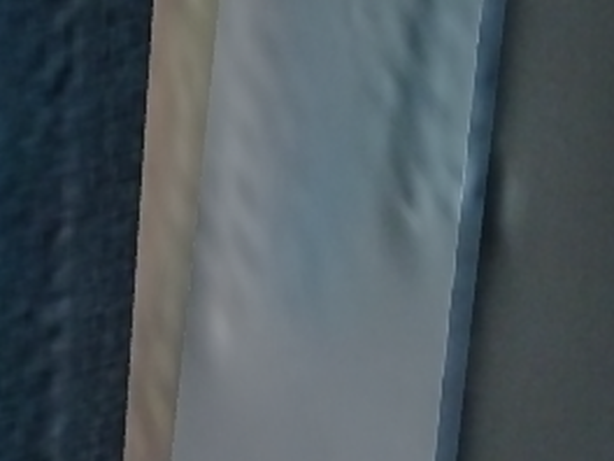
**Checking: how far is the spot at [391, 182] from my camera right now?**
707 mm

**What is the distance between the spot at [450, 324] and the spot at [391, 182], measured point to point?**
23 mm

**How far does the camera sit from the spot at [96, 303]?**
975 mm

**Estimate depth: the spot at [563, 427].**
684 mm

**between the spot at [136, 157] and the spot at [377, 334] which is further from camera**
the spot at [136, 157]

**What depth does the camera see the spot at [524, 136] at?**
676 mm

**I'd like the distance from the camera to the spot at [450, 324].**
701 mm

